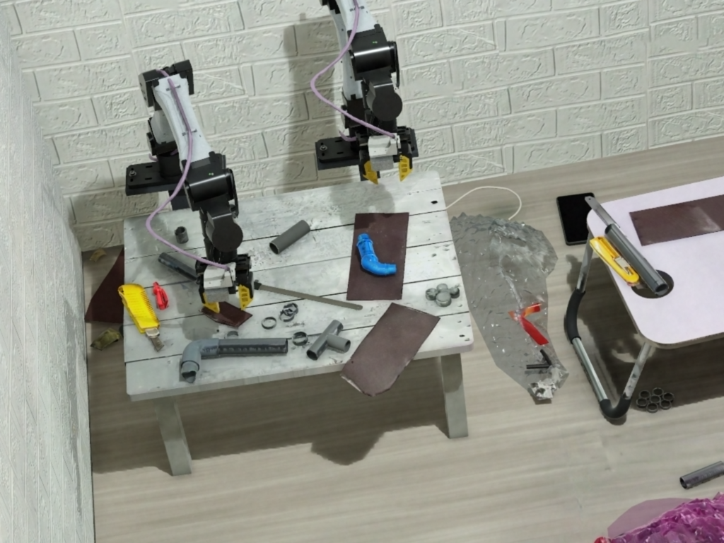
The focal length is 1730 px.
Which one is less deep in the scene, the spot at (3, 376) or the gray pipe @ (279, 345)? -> The spot at (3, 376)
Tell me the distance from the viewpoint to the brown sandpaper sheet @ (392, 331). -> 3.20 metres
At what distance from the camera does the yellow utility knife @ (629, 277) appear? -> 3.28 metres
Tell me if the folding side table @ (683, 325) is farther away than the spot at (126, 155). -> Nope
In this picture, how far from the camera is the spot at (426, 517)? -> 3.27 metres
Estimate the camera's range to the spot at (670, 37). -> 3.80 metres
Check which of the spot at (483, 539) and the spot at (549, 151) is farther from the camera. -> The spot at (549, 151)
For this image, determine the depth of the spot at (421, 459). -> 3.38 metres
